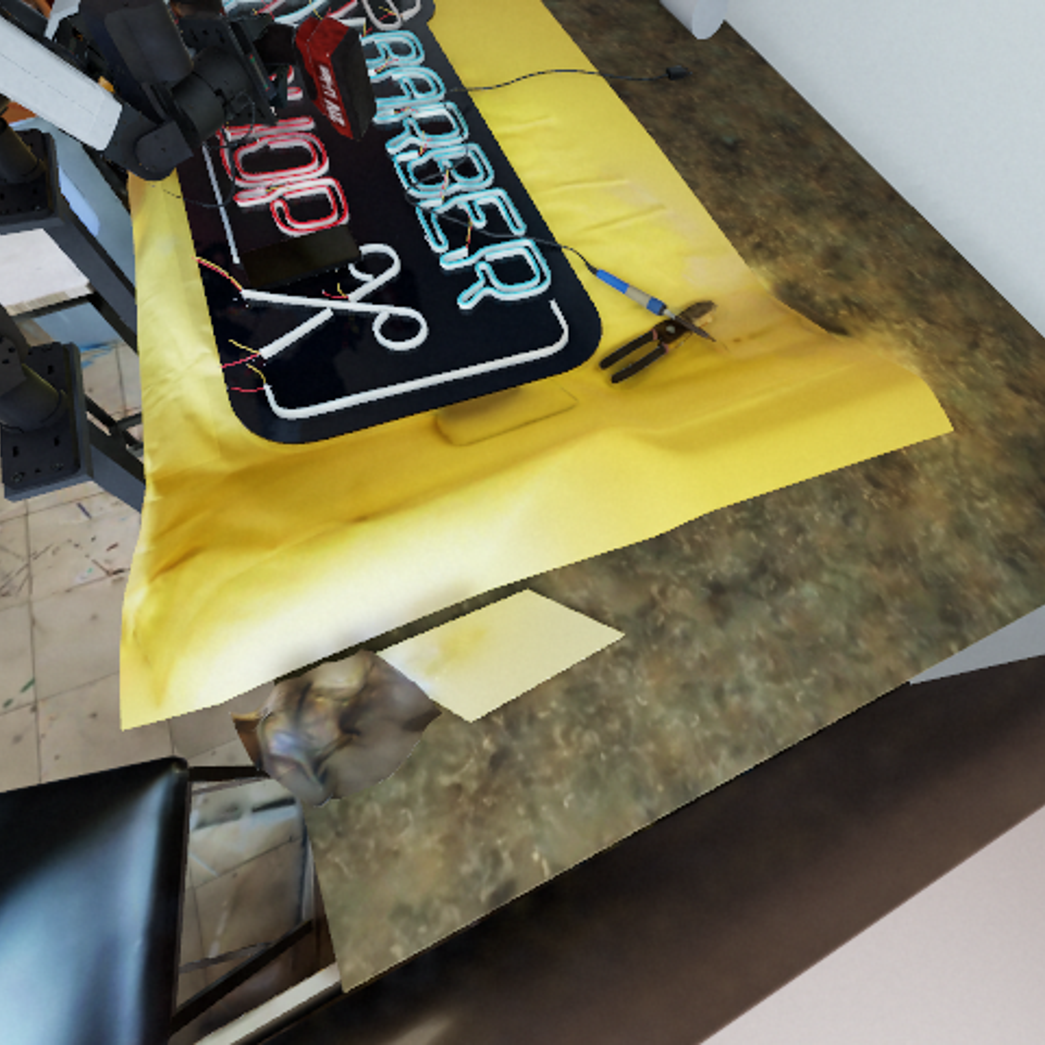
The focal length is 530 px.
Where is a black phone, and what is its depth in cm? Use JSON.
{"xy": [273, 264], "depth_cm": 76.1}
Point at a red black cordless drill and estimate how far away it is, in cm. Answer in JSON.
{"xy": [345, 79], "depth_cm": 65.2}
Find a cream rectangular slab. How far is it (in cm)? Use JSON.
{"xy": [545, 641], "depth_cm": 58.2}
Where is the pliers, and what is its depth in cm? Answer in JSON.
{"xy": [673, 332], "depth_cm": 78.6}
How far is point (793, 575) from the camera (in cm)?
64.8
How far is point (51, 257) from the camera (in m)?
1.027
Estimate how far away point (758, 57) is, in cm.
117.2
